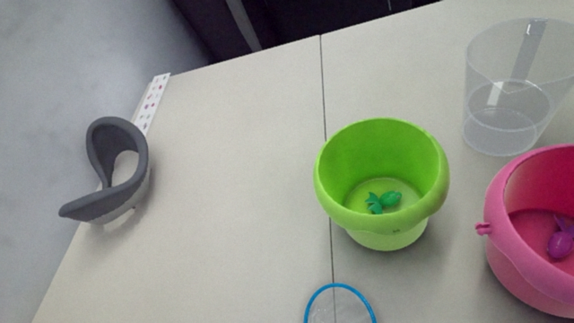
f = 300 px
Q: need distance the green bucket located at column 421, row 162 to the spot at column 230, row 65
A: 18.2 inches
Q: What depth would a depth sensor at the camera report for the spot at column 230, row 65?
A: 24.5 inches
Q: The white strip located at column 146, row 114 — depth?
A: 24.1 inches
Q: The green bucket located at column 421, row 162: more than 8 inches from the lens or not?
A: yes
